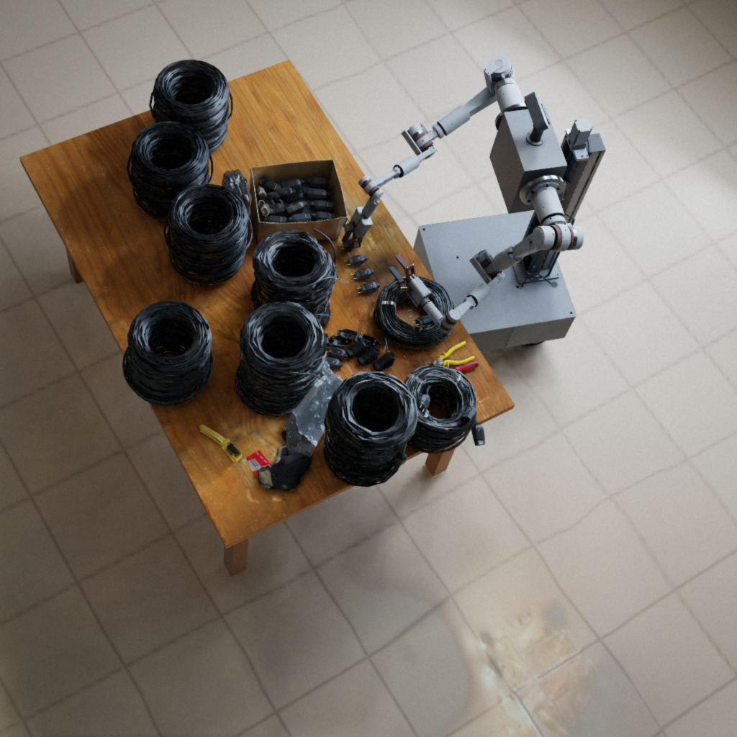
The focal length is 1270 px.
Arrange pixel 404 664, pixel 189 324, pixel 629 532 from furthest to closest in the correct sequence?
pixel 629 532
pixel 404 664
pixel 189 324

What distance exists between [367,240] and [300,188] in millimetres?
332

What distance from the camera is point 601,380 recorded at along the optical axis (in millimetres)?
5715

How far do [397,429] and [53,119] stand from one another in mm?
2765

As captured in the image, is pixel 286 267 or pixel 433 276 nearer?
pixel 286 267

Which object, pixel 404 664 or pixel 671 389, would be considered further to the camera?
pixel 671 389

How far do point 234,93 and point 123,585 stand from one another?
2059 millimetres

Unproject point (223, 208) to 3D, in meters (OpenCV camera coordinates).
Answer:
(-0.539, -0.595, 4.701)

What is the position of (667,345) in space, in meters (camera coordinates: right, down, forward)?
(1.379, -0.105, 5.836)

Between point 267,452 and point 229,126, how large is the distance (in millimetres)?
1448

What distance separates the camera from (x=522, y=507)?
17.685 feet

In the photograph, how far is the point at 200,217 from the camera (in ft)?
15.69

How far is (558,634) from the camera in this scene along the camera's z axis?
5156 millimetres

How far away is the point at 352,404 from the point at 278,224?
88.1 cm

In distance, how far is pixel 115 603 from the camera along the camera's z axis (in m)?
5.01

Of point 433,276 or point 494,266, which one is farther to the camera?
point 433,276

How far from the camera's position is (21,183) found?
5841 millimetres

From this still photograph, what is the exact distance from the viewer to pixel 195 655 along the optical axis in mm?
4953

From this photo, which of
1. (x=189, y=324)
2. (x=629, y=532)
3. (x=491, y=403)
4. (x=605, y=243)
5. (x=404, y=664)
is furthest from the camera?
(x=605, y=243)

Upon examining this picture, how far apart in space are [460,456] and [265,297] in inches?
52.11

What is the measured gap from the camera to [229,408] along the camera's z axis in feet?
15.06

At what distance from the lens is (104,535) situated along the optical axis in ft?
16.83

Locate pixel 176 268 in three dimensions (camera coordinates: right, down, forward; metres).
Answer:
(-0.725, -0.377, 4.783)
